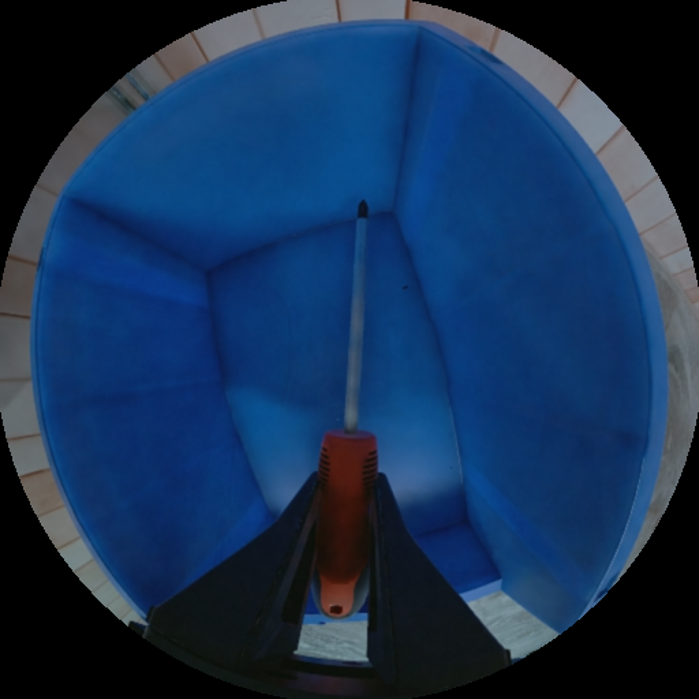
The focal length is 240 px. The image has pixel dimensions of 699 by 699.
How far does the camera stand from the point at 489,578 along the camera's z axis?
0.230ft

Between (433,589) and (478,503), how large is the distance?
0.092 metres

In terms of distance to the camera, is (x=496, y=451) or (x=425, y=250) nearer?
(x=496, y=451)

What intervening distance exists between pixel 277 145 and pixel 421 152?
53mm

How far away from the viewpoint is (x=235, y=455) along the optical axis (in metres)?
0.121

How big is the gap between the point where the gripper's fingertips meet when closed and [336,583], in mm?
44

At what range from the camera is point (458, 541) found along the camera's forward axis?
0.105 m

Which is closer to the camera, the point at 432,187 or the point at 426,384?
the point at 432,187

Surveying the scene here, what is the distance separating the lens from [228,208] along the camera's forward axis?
0.091m

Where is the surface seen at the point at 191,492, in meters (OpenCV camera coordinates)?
(-0.069, 0.062, 0.078)

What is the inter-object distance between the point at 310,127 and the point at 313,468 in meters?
0.163

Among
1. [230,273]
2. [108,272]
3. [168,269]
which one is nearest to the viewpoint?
[108,272]

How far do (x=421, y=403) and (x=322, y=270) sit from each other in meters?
0.090

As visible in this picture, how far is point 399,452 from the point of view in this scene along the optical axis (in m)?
0.125

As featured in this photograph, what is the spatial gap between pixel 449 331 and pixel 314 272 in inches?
3.08

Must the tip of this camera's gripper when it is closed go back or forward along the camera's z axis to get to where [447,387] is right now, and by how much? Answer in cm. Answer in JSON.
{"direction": "forward", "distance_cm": 3.6}

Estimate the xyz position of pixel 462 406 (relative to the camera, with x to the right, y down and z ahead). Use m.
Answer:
(0.054, 0.027, 0.106)

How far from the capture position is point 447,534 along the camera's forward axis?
0.375ft

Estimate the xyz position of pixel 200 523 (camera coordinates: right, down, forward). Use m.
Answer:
(-0.065, 0.076, 0.073)

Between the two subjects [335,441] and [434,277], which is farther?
[434,277]

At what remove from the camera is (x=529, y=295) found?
46 mm

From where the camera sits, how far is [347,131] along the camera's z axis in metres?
0.067

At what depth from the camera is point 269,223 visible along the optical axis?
11.4 centimetres

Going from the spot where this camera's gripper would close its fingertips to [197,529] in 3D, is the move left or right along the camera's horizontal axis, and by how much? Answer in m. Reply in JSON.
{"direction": "left", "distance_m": 0.065}

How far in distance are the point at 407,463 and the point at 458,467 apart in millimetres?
32

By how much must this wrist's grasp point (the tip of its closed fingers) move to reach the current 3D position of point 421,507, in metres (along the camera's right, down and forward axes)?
(0.044, 0.043, 0.035)

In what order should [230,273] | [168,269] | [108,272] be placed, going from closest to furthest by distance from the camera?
[108,272] → [168,269] → [230,273]
